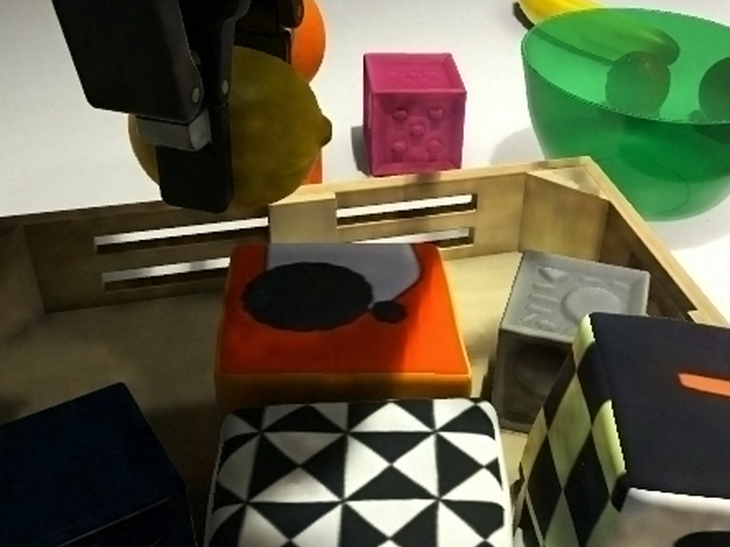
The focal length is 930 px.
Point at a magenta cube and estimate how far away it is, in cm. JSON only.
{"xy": [393, 94], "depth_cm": 51.8}
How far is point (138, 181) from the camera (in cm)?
52.4
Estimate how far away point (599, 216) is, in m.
0.448
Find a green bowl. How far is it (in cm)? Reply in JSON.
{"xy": [666, 110], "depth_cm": 58.6}
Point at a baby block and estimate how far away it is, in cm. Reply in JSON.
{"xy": [679, 529], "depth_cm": 25.6}
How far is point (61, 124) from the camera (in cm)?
57.1
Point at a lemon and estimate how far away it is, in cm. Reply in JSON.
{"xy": [272, 97], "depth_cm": 28.6}
